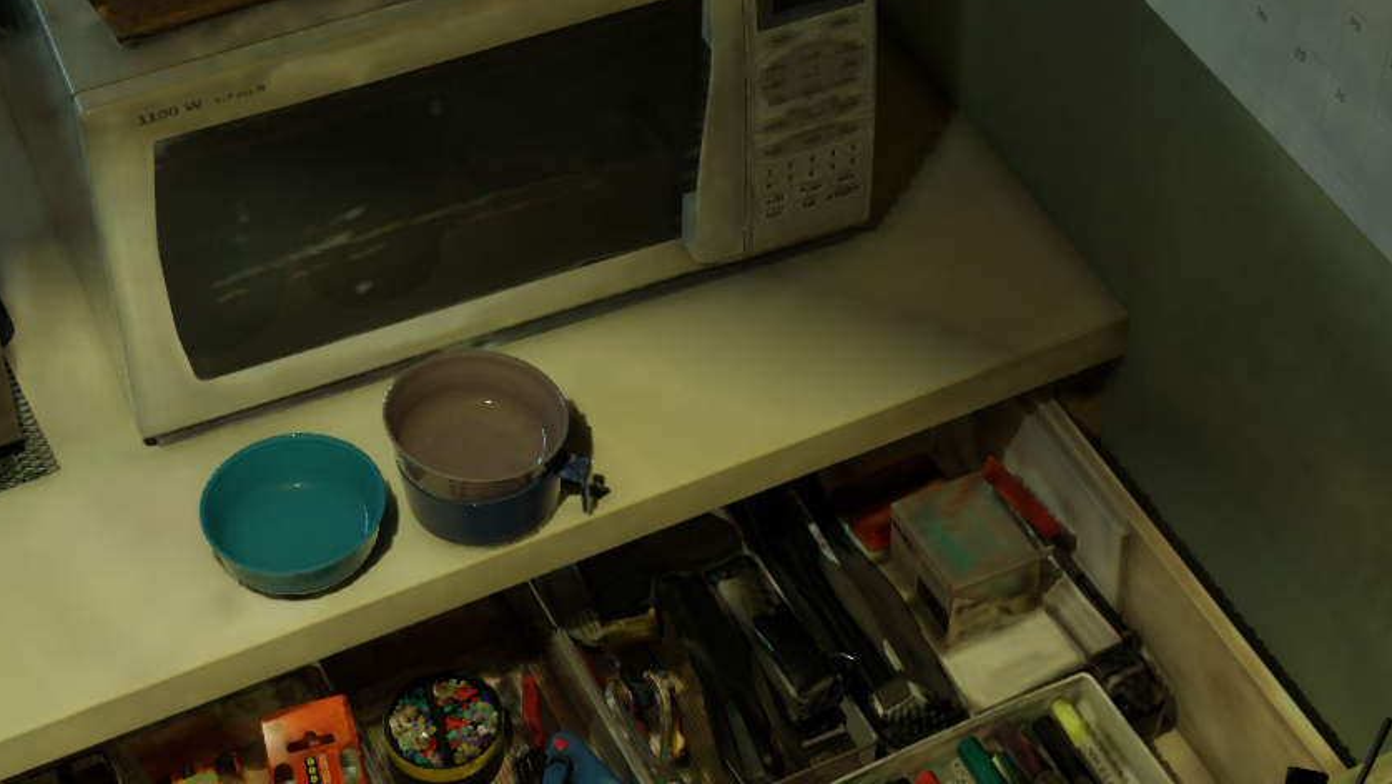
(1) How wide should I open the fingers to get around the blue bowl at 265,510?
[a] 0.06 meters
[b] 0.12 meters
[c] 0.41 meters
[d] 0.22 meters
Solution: [b]
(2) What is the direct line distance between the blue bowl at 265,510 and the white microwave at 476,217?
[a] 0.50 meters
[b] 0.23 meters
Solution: [b]
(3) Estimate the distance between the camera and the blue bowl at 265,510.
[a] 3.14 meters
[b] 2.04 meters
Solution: [b]
